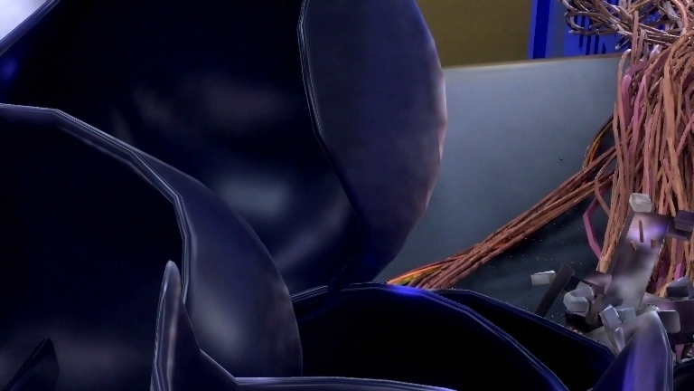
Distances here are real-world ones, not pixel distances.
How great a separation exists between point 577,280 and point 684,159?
0.16m

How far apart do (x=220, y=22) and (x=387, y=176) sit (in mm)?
93

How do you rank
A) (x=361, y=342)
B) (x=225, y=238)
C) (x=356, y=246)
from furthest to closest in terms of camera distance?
(x=361, y=342) → (x=356, y=246) → (x=225, y=238)

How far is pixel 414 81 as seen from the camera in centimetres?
58.1

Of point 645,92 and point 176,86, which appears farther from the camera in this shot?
point 645,92

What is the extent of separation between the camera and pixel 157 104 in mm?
640

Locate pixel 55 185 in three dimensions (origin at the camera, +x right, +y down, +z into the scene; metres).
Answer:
(-0.065, -0.002, 0.572)

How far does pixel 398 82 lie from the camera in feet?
1.88

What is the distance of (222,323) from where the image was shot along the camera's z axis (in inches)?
20.45

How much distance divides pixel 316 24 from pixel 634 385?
116mm

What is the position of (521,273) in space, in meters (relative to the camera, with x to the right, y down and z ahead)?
(0.064, 0.029, 0.944)

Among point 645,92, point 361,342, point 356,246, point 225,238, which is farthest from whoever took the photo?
point 645,92

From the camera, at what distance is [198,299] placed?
1.696 feet

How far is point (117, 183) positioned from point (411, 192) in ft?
0.22

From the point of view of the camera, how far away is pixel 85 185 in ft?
1.86

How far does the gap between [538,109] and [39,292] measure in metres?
0.46

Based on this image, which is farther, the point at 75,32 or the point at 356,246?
the point at 75,32

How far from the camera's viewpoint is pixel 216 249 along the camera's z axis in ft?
1.73

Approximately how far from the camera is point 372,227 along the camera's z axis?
1.856 ft

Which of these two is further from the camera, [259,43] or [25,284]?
[259,43]

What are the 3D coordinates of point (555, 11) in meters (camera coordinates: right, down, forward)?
(0.143, -0.126, 1.768)

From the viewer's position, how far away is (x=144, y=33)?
63.4 cm

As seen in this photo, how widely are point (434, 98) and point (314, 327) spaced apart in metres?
0.06
